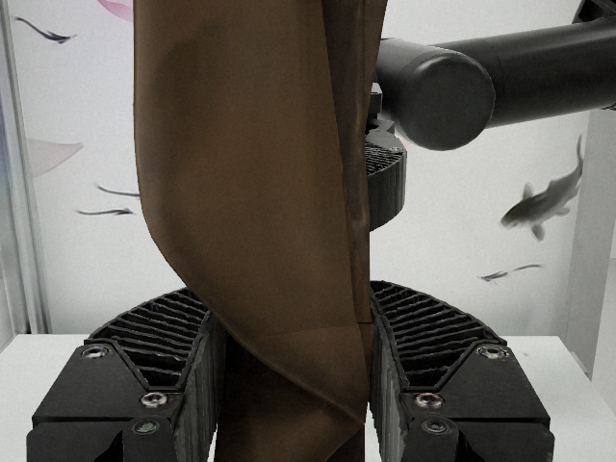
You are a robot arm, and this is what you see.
| the spot at [78, 373] camera depth | 13.1 centimeters |
| direct distance the spot at [140, 340]–the spot at [78, 373] | 1.9 centimeters |
| the spot at [312, 174] camera range | 14.0 centimeters |
| farther from lens, the spot at [140, 340] or the spot at [107, 128] | The spot at [107, 128] |
| the spot at [537, 332] depth value | 89.5 centimeters |
| viewer distance to the spot at [597, 267] | 84.9 centimeters |
| depth at the spot at [101, 192] | 84.4 centimeters |
